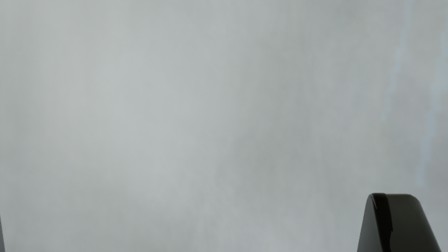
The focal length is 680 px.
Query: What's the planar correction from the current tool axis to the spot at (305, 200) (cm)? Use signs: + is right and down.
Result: [7.3, 15.8]
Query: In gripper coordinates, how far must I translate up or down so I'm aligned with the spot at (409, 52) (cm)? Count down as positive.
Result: 6.7
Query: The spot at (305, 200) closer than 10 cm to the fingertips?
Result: No
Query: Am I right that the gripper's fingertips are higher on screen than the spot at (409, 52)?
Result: No
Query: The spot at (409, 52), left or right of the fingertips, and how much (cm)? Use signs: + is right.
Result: 10.8
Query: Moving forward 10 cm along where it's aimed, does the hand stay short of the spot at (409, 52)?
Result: Yes
